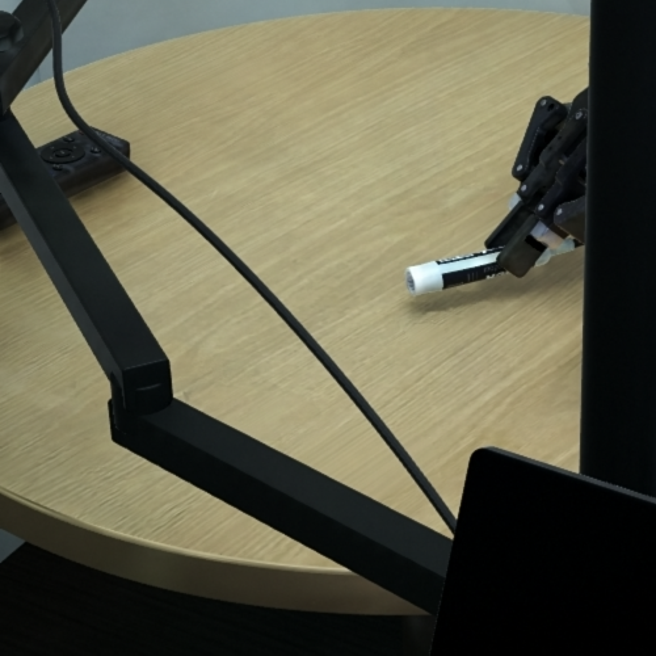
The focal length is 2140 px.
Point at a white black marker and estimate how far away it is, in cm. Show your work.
Position in the image: (475, 265)
Endpoints: (405, 282), (497, 263)
Apparent size = sqrt((497 - 405)^2 + (282 - 263)^2) = 94 px
True size: about 5.8 cm
Distance = focal length * true size / apparent size = 2140 * 5.8 / 94 = 132.0 cm
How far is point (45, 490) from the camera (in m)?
1.18
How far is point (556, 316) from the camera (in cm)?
133.2
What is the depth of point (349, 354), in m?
1.30
